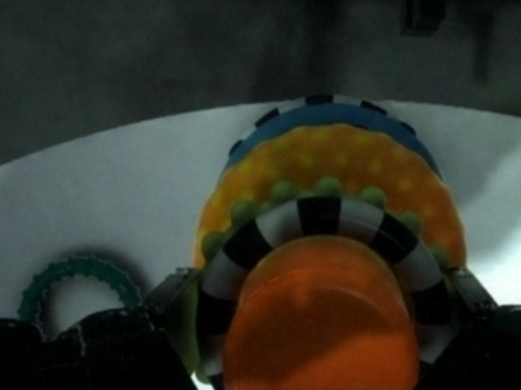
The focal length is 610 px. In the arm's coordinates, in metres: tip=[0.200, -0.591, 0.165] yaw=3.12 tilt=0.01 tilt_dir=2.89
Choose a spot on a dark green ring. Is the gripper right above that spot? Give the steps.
Dark green ring: pixel (99, 271)
Spot straight below the gripper: (328, 219)
Gap right in the image ≈ -0.111 m
Gap up in the image ≈ -0.028 m
Image right, in the arm's axes = (cos(yaw), sin(yaw)) = (cos(3.12), sin(3.12)) = (-1.000, 0.022)
Image up, in the arm's axes = (-sin(yaw), cos(yaw)) = (-0.022, -1.000)
Move = gap right * image right + gap up * image up = -0.111 * (-1.000, 0.022) + (-0.028) * (-0.022, -1.000) = (0.112, 0.026) m
New position = tip + move = (0.200, -0.591) + (0.112, 0.026) = (0.312, -0.565) m
Length of the move = sqrt(0.112^2 + 0.026^2) = 0.115 m
Lined up (within 0.02 m)? 0.115 >= 0.02, so no
